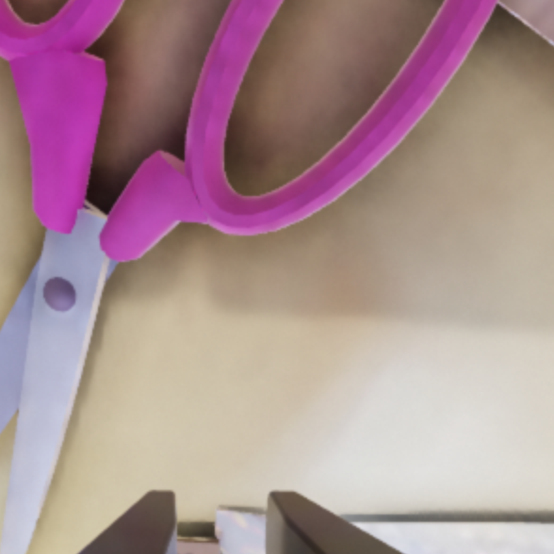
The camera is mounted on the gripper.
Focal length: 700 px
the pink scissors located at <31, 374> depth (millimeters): 165
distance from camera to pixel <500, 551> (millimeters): 188
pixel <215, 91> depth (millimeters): 137
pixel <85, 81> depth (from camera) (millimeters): 141
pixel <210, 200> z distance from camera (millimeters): 142
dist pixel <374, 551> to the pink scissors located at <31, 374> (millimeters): 112
